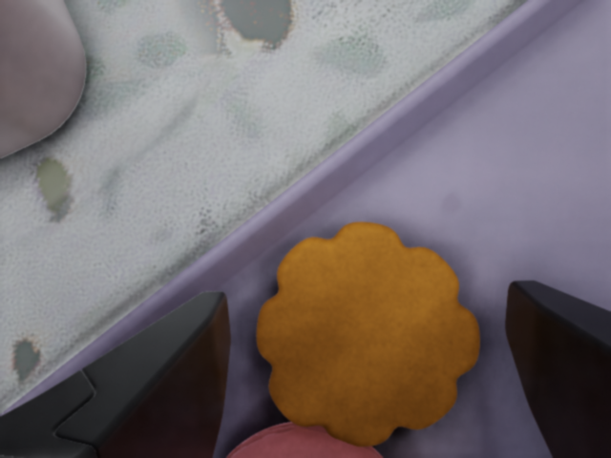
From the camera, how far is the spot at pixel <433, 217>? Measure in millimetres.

129 millimetres.

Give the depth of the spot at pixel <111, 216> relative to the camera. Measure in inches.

5.3 inches.

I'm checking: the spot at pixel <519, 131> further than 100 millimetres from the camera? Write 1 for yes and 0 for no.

1

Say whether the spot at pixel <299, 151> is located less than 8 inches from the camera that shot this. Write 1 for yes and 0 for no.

1

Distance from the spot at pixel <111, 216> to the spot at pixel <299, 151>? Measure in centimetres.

4.3 centimetres.

